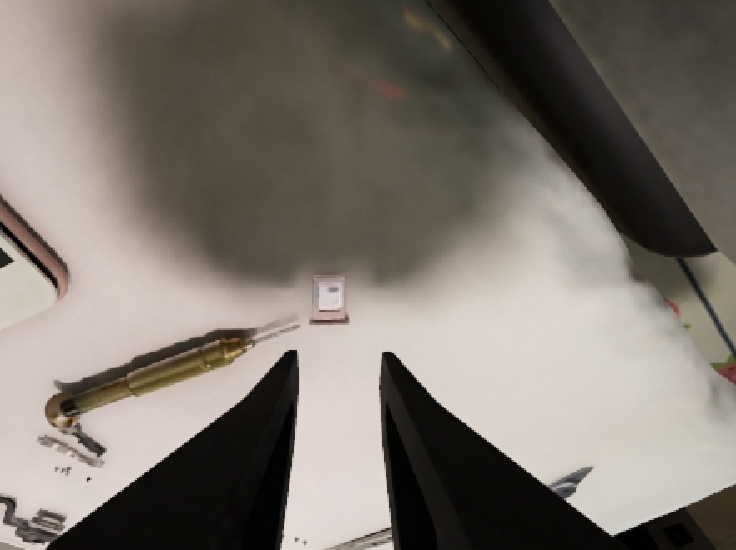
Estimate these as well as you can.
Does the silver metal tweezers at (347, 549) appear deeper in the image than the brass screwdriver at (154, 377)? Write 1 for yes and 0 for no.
1
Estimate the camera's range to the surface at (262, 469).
About 6.8 cm
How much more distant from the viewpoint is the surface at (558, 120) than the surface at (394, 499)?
About 7.5 cm
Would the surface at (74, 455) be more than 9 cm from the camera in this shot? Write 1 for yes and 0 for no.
1
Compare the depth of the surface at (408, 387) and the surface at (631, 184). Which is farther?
The surface at (631, 184)
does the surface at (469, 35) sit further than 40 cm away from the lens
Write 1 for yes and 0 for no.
0
